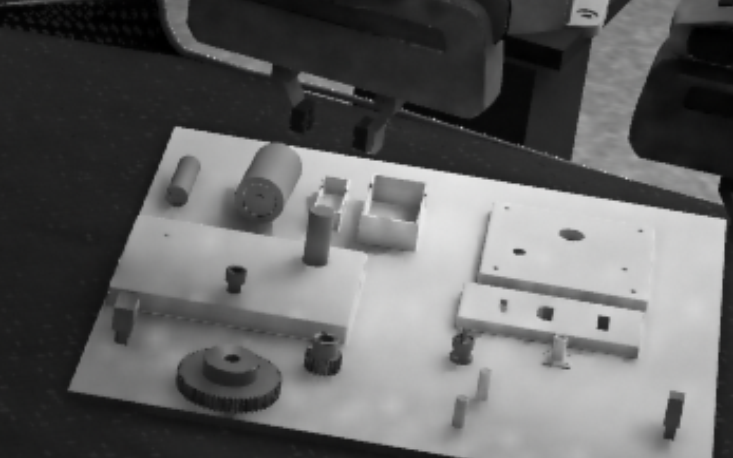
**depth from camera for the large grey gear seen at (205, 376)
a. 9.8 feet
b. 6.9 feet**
b

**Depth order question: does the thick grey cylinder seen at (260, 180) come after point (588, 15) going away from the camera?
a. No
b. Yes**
a

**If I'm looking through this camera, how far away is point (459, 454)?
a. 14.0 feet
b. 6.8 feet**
b

